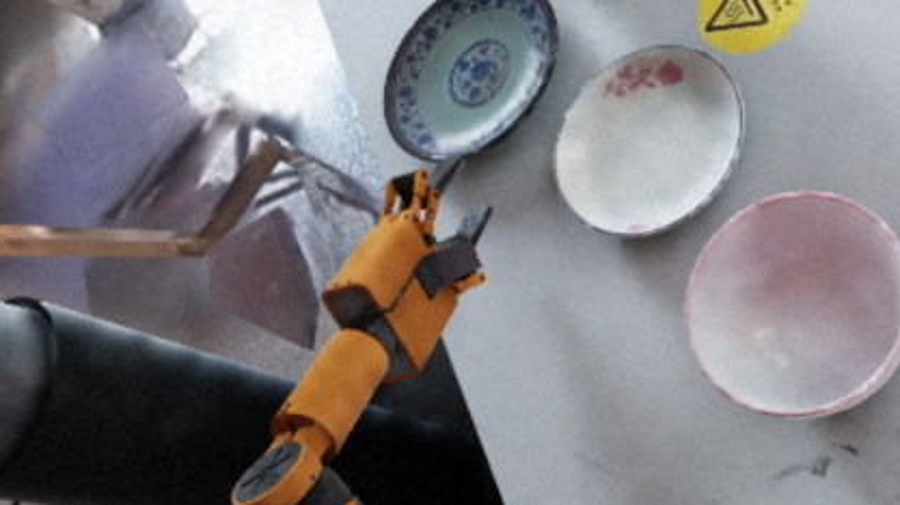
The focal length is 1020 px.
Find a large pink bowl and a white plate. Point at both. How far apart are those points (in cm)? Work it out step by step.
Large pink bowl: at (788, 348), depth ~ 72.0 cm
White plate: at (609, 152), depth ~ 86.7 cm
Offset in the image plane ~ 19.3 cm
Depth offset = 86.7 - 72.0 = 14.7 cm
Total distance = sqrt(offset in the image plane**2 + depth offset**2) = sqrt(19.3**2 + 14.7**2) = 24.3 cm
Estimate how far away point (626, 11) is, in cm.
92.0
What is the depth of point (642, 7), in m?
0.913
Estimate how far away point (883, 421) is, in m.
0.681
